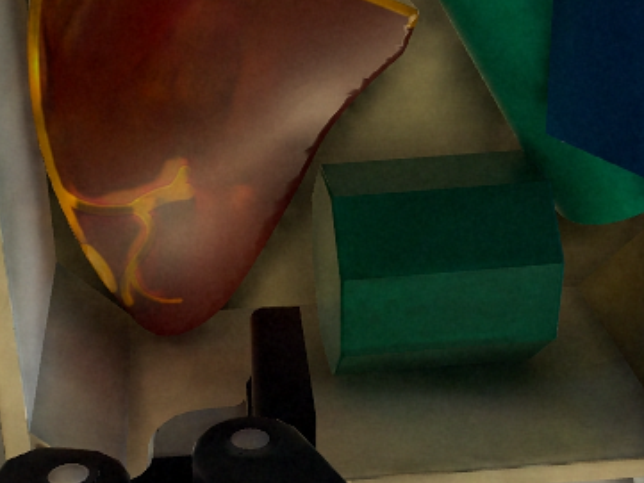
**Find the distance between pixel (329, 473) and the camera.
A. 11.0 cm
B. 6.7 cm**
A.

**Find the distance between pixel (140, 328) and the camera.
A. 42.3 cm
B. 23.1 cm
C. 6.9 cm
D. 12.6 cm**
B.

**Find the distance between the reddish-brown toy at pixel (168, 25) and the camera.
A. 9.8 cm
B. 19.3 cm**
B.

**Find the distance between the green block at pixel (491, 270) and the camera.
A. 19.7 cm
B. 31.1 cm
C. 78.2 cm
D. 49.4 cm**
A.

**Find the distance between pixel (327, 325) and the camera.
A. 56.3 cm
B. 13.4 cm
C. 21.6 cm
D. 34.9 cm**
C.

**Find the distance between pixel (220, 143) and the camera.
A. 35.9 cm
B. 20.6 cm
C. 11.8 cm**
B.

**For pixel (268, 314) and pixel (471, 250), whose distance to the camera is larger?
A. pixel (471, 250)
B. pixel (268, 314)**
A.

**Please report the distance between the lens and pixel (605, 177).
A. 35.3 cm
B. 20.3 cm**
B.

